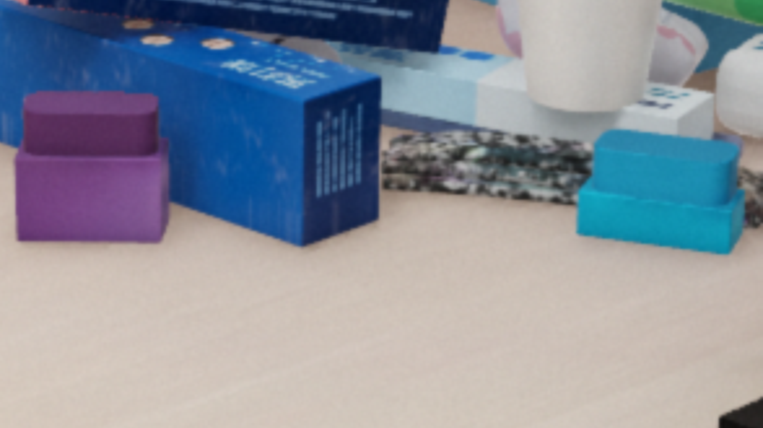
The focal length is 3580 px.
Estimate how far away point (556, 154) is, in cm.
154.9
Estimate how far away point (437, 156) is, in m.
1.566
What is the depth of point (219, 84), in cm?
151.5
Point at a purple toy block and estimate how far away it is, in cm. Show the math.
Location: (63, 164)
Opposite edges: (15, 167), (168, 167)
Span in the image = 168 - 15 = 153 px
True span ≈ 6.4 cm
Depth = focal length · true span / span in the image = 3580 · 6.4 / 153 = 149.8 cm
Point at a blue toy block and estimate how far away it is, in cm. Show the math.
Location: (637, 193)
Opposite edges: (586, 180), (744, 200)
Span in the image = √((744 - 586)² + (200 - 180)²) = 159 px
True span ≈ 6.5 cm
Depth = focal length · true span / span in the image = 3580 · 6.5 / 159 = 146.4 cm
